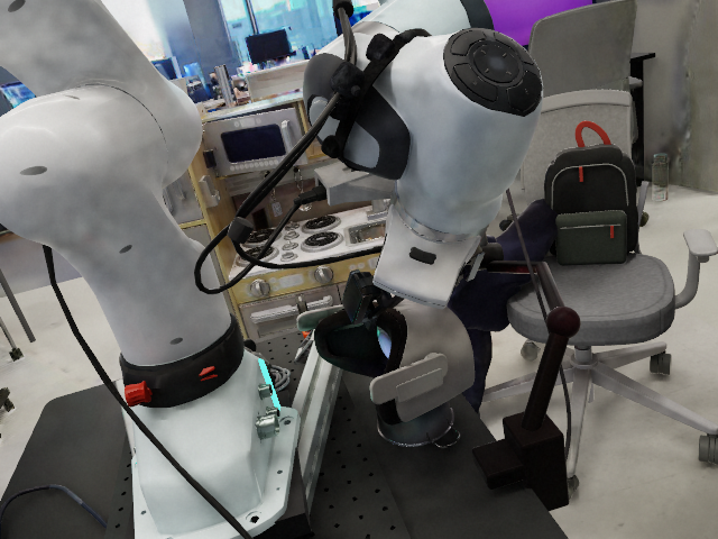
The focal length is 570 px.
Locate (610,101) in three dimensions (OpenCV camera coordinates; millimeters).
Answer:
(693, -461, 1579)

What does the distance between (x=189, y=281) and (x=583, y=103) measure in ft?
4.679

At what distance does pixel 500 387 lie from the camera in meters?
1.638

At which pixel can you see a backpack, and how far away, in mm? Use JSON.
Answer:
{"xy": [581, 202], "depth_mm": 1504}

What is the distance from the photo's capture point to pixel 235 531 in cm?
50.7

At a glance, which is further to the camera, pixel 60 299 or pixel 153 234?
pixel 60 299

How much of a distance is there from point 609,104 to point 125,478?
4.911 ft

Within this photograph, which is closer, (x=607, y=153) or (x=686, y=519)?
(x=686, y=519)

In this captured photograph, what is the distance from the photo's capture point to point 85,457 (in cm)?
77.2

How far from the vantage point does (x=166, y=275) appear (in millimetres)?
505

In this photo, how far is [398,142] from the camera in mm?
403

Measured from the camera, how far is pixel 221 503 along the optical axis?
0.512 m

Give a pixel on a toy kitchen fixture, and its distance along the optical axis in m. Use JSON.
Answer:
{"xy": [347, 236], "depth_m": 1.756}

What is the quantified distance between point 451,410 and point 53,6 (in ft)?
1.889

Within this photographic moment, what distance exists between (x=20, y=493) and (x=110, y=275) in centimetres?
40.5

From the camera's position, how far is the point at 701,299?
6.751 ft

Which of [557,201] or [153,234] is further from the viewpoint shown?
[557,201]

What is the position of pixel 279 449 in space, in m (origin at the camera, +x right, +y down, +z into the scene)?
(-0.082, 0.186, 0.594)

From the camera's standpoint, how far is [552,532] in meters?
0.525
